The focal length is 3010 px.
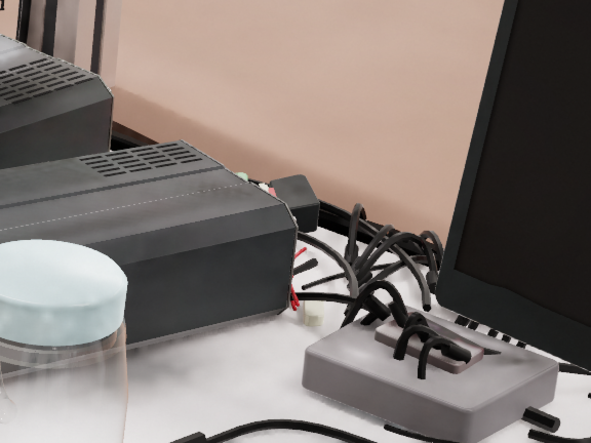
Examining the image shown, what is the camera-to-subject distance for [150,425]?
1330mm

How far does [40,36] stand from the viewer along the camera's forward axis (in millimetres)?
1658

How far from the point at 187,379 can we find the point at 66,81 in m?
0.233

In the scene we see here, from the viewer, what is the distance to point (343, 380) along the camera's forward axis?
4.464 feet

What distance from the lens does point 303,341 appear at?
56.05 inches

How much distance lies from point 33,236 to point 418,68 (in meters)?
0.467

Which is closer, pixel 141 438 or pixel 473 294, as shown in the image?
pixel 473 294

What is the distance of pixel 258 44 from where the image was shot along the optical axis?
1.786 metres

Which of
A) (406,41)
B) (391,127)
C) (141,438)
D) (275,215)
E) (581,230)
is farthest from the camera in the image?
(406,41)

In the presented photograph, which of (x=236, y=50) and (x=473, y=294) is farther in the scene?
(x=236, y=50)

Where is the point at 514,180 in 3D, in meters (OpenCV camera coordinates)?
(0.081, -0.015, 1.107)

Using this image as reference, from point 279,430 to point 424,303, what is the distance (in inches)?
4.88

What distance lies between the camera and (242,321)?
1.432 metres

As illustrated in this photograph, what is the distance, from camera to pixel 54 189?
4.641ft

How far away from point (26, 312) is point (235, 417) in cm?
19.0

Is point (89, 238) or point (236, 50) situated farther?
point (236, 50)

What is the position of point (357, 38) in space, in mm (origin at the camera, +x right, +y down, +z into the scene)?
(37, -110, 1814)

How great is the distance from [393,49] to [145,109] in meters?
0.204

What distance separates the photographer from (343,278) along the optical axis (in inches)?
58.87

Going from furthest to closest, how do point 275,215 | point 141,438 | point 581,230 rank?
point 275,215 > point 141,438 > point 581,230

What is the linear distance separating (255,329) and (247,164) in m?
0.197

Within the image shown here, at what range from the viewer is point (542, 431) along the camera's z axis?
136.4 centimetres

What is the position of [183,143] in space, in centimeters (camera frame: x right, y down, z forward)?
(-5.5, -3.9, 148.4)
